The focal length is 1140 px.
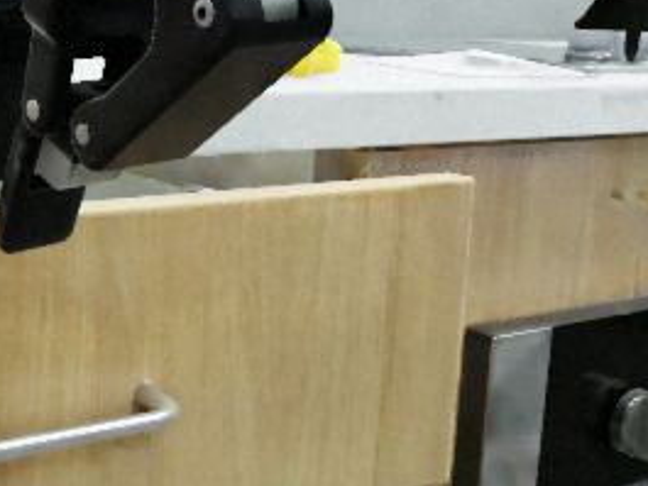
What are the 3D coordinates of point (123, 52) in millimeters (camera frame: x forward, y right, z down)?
(256, -46, -43)

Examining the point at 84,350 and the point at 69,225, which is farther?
the point at 84,350

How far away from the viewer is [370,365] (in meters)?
0.52

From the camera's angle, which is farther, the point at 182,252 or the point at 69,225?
the point at 182,252

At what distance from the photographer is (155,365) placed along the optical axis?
0.44 m

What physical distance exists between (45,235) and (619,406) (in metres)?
0.52

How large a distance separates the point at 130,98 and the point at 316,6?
4.0 centimetres

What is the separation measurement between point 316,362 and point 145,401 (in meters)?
0.09

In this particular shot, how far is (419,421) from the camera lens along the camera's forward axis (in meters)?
0.54

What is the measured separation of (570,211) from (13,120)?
18.72 inches

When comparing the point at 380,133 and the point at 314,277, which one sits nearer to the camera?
the point at 314,277

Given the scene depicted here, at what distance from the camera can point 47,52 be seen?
0.777ft

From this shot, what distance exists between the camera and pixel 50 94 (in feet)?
0.79

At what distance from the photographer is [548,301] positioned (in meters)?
0.71

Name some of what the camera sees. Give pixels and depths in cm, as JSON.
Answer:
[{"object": "oven knob", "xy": [639, 428], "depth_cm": 72.2}]

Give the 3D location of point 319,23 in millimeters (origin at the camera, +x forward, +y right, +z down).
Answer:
(214, -1, -41)

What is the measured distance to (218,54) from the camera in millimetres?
202

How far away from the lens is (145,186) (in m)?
0.69
